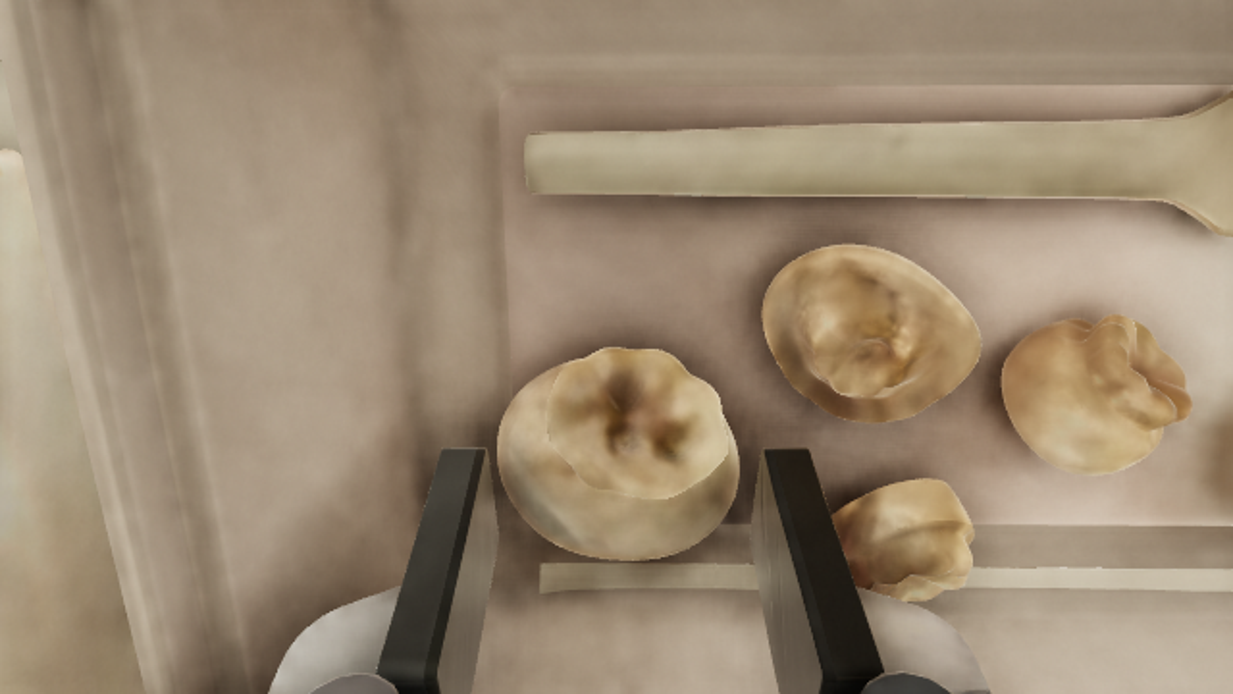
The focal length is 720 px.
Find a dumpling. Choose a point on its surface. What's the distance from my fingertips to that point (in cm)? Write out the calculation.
Where the fingertips would meet: at (625, 482), depth ≈ 11.6 cm
Dumpling: at (885, 347), depth ≈ 10.5 cm
Forward = object depth - fingertip depth = 10.5 - 11.6 = -1.1 cm
Right of the fingertips ≈ 3.8 cm
Down from the fingertips ≈ -2.2 cm
Straight-line distance = sqrt(forward^2 + right^2 + down^2) = sqrt((-1.1)^2 + 3.8^2 + (-2.2)^2) = 4.5 cm
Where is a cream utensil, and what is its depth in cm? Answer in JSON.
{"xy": [1203, 174], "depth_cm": 10.7}
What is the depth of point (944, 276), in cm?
11.6
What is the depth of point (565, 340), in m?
0.120
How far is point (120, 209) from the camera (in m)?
0.079
